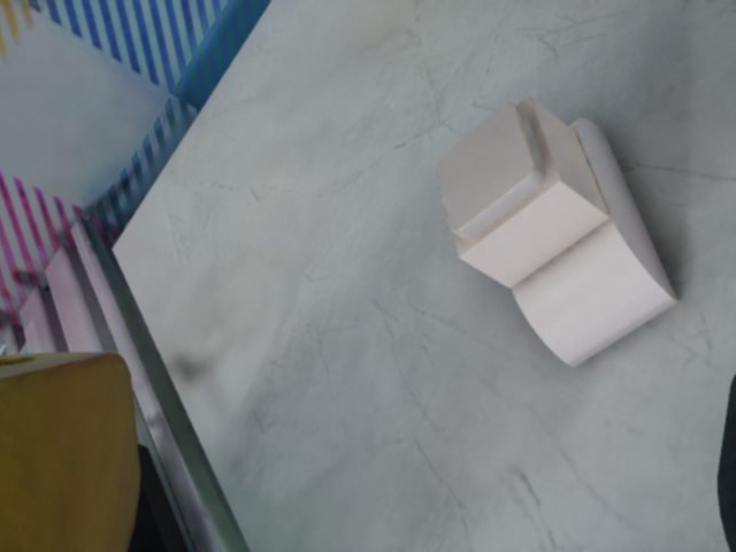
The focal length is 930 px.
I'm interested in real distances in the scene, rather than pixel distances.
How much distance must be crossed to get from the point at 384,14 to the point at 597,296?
20.1 cm

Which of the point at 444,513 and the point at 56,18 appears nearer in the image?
the point at 444,513

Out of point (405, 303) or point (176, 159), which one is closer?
point (405, 303)

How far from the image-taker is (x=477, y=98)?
12.25 inches

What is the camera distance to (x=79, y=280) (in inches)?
20.90

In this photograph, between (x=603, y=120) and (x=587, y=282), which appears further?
(x=603, y=120)

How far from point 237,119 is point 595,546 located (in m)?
0.296

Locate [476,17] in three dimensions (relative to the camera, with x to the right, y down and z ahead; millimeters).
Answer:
(39, -92, 331)

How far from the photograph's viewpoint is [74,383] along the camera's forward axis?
0.064m

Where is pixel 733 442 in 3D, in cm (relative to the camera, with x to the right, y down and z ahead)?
(3.0, 1.4, 7.6)

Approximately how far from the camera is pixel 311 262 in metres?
0.347

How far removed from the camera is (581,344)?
0.229 metres

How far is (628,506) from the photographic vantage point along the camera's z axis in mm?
208

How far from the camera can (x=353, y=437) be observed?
28.8 centimetres

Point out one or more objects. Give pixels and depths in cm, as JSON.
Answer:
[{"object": "small white toy brick", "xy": [485, 186], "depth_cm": 21.9}]

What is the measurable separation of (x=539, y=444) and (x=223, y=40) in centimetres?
38.4

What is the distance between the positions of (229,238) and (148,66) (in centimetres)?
18.1

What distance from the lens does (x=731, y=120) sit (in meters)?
0.229
